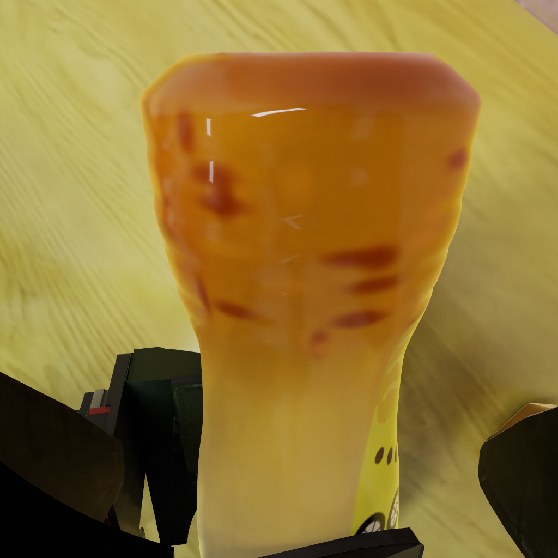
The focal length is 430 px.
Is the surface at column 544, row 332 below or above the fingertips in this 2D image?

The surface at column 544, row 332 appears above the fingertips in the 2D image.

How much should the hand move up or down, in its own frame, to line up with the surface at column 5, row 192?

In the gripper's frame, the surface at column 5, row 192's up/down displacement from the approach line is 5.2 cm up.

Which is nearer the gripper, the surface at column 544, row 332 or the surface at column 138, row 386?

Between the surface at column 138, row 386 and the surface at column 544, row 332, the end effector is closest to the surface at column 138, row 386.

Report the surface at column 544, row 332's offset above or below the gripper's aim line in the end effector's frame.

For the arm to point straight at the surface at column 544, row 332, its up/down shift in the gripper's frame is 3.1 cm down.

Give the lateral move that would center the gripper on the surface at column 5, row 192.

The lateral shift required before the jaws line up with the surface at column 5, row 192 is 22.3 cm to the left.

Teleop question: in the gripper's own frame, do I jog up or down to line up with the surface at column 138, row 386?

For pointing at the surface at column 138, row 386, the required vertical shift in gripper coordinates is down.

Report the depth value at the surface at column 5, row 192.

From where the picture was taken, the surface at column 5, row 192 is about 34.0 cm away.

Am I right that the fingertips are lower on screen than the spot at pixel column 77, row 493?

No.

